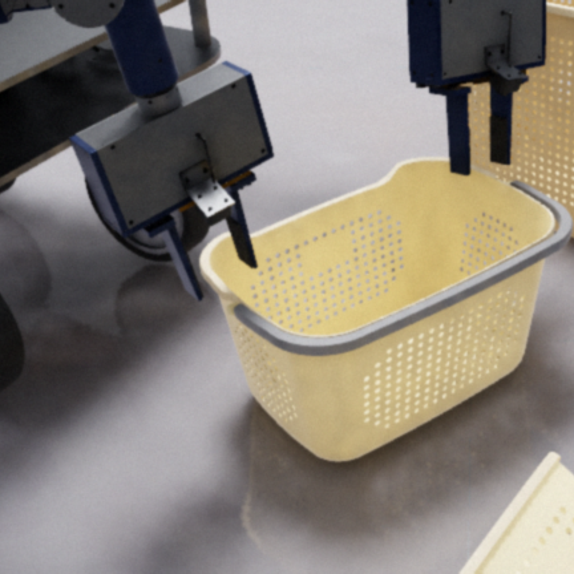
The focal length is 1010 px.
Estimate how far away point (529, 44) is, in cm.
106.0
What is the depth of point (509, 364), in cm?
105.8
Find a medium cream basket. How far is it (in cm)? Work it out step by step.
Pixel: (378, 354)
Edges: (241, 365), (572, 227)
Apparent size = √((572 - 241)² + (365 - 227)²) = 359 px
Real size ≈ 34.9 cm
Depth = focal length · real size / apparent size = 1010 · 34.9 / 359 = 98.2 cm
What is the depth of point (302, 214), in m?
1.069
